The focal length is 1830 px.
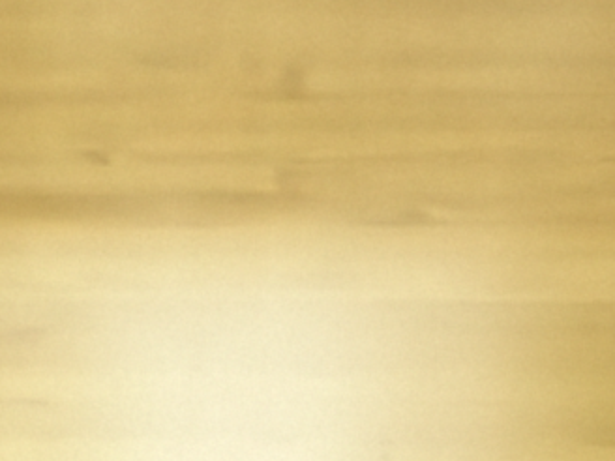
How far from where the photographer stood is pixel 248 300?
0.393m

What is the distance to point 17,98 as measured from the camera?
0.388 meters

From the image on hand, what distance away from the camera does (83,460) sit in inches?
15.53

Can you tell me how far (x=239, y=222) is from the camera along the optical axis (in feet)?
1.287

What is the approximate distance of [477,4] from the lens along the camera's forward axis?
39.1 cm
